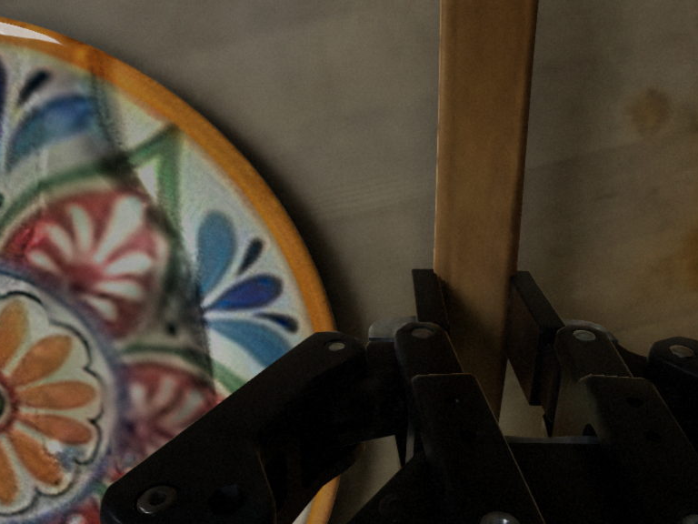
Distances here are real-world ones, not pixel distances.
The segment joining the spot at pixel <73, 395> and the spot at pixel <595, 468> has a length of 189mm.
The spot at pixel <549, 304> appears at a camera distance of 143mm.
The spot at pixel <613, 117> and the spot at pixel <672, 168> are 29mm apart.
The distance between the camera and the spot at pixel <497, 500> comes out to 74mm.
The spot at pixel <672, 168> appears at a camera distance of 202mm.
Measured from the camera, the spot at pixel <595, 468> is 89mm away.
